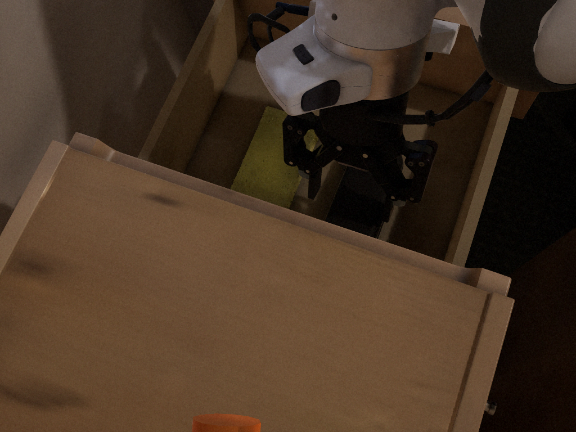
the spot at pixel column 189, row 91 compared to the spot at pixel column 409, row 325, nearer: the spot at pixel column 409, row 325
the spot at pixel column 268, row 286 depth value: 43.8 cm
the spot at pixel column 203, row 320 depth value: 43.4 cm
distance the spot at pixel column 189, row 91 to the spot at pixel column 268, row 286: 27.7 cm
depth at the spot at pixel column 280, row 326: 42.7 cm
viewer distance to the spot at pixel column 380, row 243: 46.8 cm
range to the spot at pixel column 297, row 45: 43.4 cm
